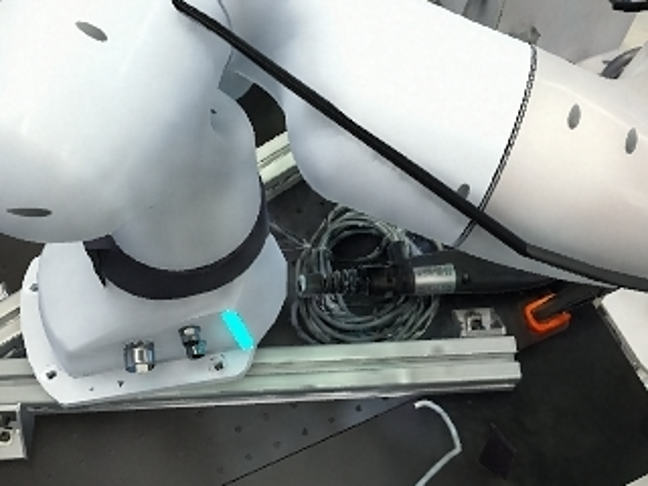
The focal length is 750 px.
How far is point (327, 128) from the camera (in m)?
0.340
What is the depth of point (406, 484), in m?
0.638
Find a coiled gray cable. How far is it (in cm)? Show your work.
Pixel: (367, 331)
Edges: (291, 318), (431, 318)
Apparent size = 431 - 291 = 140 px
Physical size ~ 12.8 cm
Distance = focal length * physical size / apparent size = 750 * 12.8 / 140 = 68.6 cm
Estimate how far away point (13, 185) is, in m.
0.295
